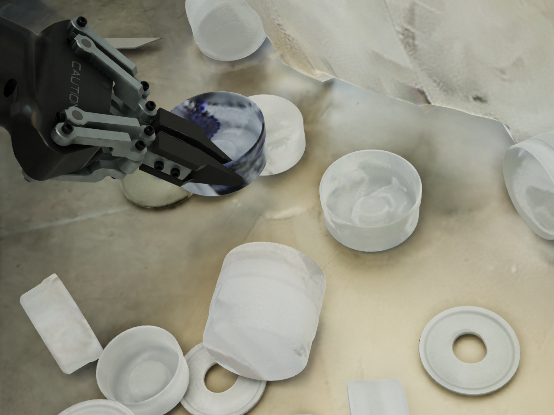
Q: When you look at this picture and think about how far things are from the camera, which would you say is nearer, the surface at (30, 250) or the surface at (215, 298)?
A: The surface at (215, 298).
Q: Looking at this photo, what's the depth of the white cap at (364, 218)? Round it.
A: 53 cm.
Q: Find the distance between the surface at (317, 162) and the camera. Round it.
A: 57 cm.
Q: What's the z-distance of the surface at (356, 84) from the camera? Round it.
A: 57 cm.
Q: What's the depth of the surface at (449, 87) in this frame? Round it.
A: 53 cm.
